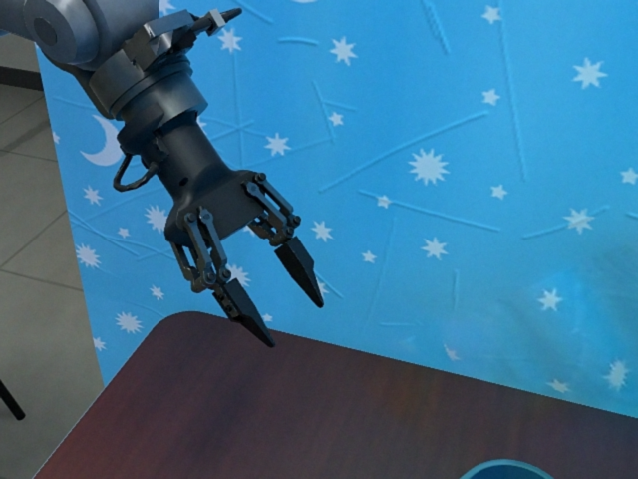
- pixel column 325, row 473 observed depth (inches): 28.9
- distance from camera to pixel column 314, row 298 (inches): 24.6
- farther from viewpoint pixel column 13, row 234 vs pixel column 143, row 412: pixel column 13, row 234
- pixel column 391, row 400 distance from lens (inches): 31.9
- viewer distance to pixel column 51, row 256 (inches): 89.1
- 3D dist pixel column 13, row 234 to pixel column 391, row 400 (inches): 73.2
